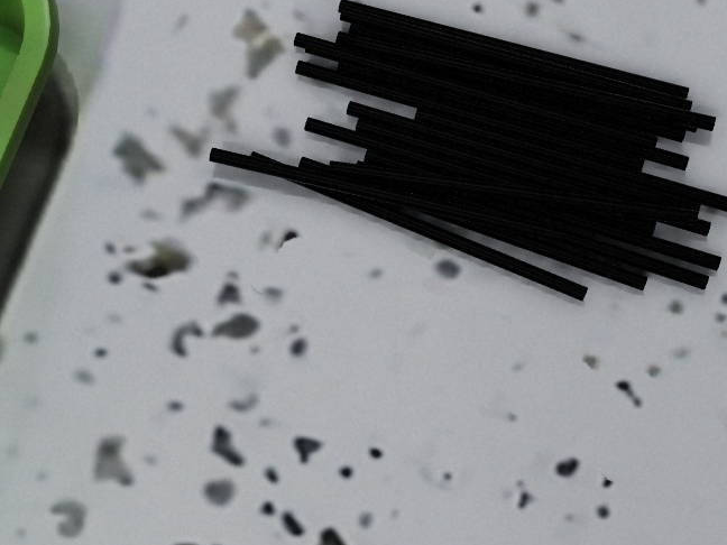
More than 0.3 m between the camera and the black straw @ (392, 194)? True or false? True
Measure the straight-line distance from the surface at (566, 211) to the black straw @ (392, 194). 0.057 m
Distance of the surface at (566, 211) from the lens? 0.425 m
Estimate the camera's range to the surface at (512, 264). 0.423 m
Looking at this photo, what's the depth of the surface at (486, 110)? 0.431 m
